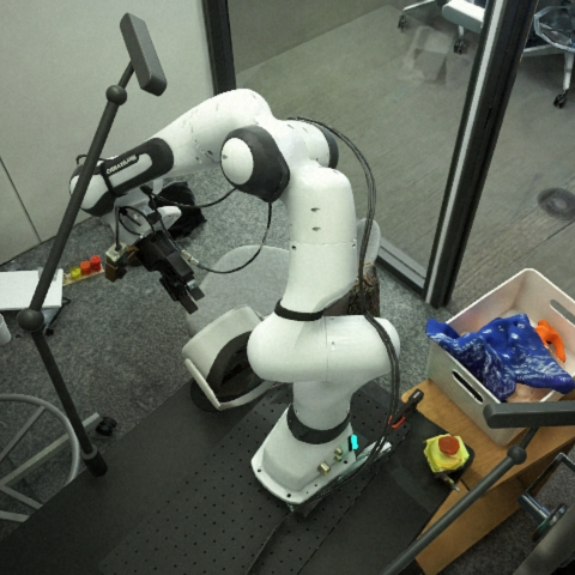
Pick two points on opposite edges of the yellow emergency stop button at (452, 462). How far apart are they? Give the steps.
Real size: about 8.2 cm
Endpoints: (430, 469), (468, 458)
Size in pixels = sqrt((468 - 430)^2 + (469 - 458)^2) = 40 px
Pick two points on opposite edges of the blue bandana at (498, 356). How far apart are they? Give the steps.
Real size: about 18.8 cm
Endpoints: (479, 378), (530, 322)
Size in pixels = sqrt((530 - 479)^2 + (378 - 322)^2) = 76 px
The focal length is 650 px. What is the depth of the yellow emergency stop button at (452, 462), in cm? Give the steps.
Depth = focal length * real size / size in pixels = 650 * 8.2 / 40 = 133.2 cm
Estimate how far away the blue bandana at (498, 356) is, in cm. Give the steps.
Depth = focal length * real size / size in pixels = 650 * 18.8 / 76 = 160.8 cm
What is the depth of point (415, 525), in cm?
130.5
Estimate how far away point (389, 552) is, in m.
1.27
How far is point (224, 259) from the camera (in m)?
2.10
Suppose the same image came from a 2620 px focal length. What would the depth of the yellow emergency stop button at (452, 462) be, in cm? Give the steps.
Depth = focal length * real size / size in pixels = 2620 * 8.2 / 40 = 537.1 cm
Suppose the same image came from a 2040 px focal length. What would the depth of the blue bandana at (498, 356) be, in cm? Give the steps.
Depth = focal length * real size / size in pixels = 2040 * 18.8 / 76 = 504.6 cm
